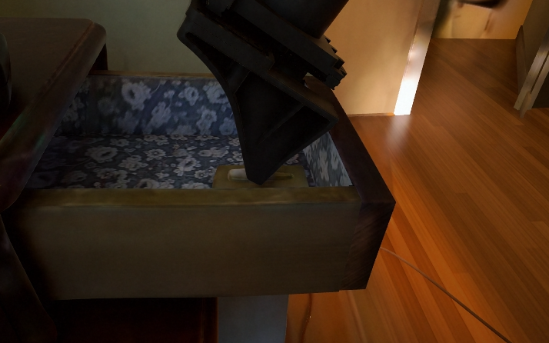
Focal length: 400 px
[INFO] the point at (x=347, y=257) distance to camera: 23.2 centimetres
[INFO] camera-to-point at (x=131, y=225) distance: 19.8 centimetres
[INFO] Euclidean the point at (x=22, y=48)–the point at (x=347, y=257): 24.8 centimetres
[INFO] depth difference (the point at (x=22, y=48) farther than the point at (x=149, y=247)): 5.1 centimetres
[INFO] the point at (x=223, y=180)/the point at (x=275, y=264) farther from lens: the point at (x=223, y=180)
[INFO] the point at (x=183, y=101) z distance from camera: 33.7 centimetres
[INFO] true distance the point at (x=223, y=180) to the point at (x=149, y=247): 10.1 centimetres
